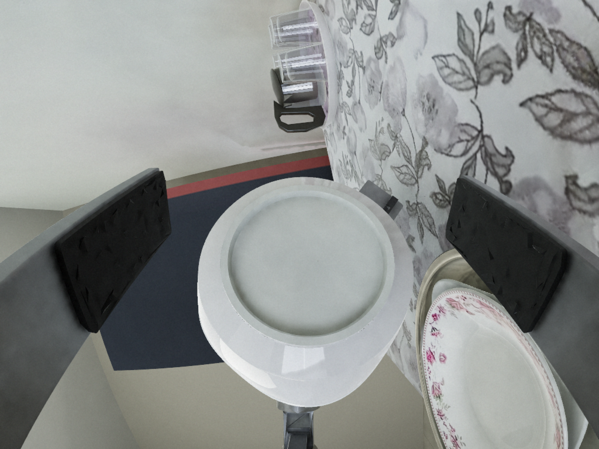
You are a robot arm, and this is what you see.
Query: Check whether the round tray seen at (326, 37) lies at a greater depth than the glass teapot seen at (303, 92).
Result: no
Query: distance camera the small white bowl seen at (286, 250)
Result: approximately 12.0 cm
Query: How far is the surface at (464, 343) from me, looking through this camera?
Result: approximately 20.4 cm
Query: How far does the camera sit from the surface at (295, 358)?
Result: approximately 10.1 cm
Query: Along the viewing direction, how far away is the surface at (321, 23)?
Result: approximately 44.3 cm
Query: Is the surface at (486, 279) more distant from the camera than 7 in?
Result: no
